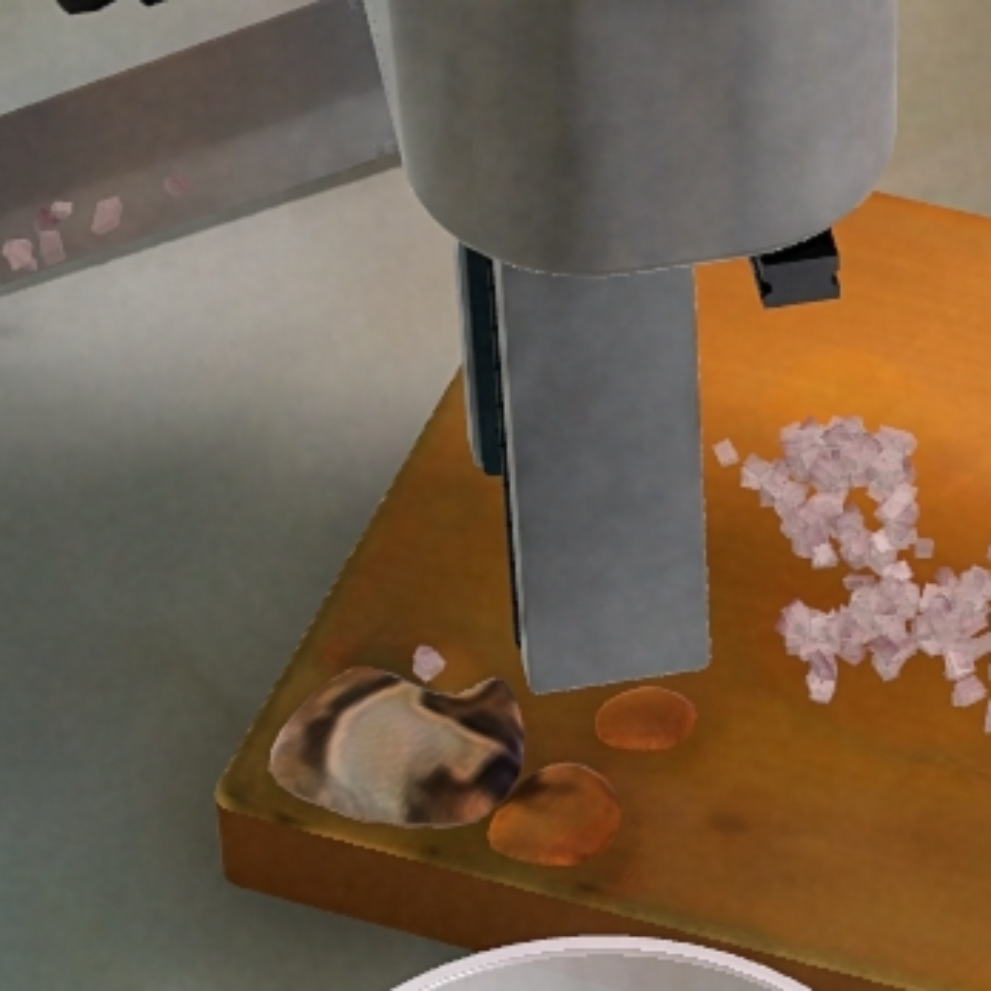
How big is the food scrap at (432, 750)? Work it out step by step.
Physical size ≈ 3.0 cm
Edges: (276, 737), (523, 759)
Apparent size = √((523 − 276)² + (759 − 737)²) = 248 px
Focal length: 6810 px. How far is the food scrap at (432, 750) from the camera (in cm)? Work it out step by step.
Distance from the camera = focal length × physical size ÷ apparent size = 6810 × 3.0 ÷ 248 = 82.4 cm
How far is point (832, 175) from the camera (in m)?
0.604
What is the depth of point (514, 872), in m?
0.800
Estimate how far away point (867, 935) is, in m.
0.791
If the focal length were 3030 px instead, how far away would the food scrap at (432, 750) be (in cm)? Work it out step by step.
Distance from the camera = focal length × physical size ÷ apparent size = 3030 × 3.0 ÷ 248 = 36.7 cm
